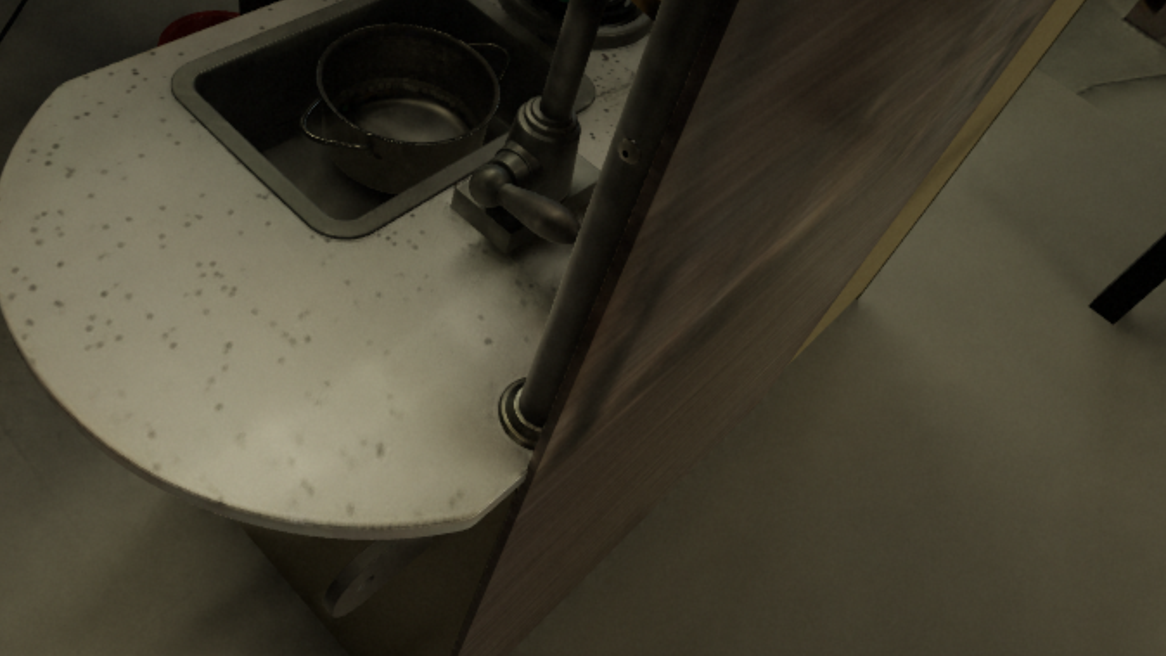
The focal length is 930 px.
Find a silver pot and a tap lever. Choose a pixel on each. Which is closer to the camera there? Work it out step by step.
Silver pot: at (443, 109), depth ~ 73.8 cm
Tap lever: at (550, 224), depth ~ 51.2 cm
Depths: 51.2 < 73.8
Answer: tap lever
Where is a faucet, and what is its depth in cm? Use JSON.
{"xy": [568, 66], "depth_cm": 50.9}
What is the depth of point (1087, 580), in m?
1.176
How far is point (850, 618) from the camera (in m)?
1.083
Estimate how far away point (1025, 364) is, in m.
1.391
